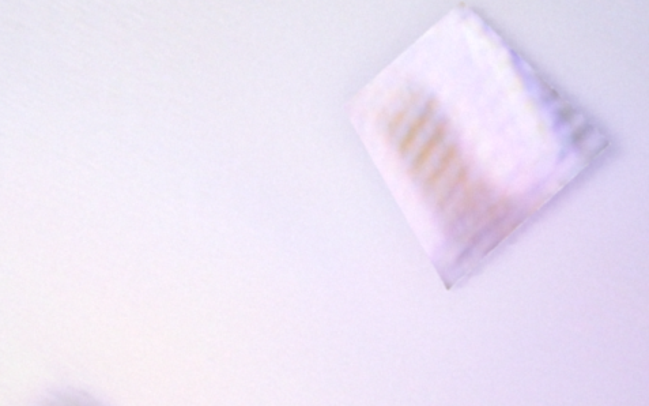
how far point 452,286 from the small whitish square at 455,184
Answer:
23 mm
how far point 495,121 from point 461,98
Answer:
10 mm
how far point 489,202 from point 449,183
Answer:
11 mm
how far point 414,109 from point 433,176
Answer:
16 mm
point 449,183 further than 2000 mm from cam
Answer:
No
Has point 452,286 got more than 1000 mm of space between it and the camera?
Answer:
No
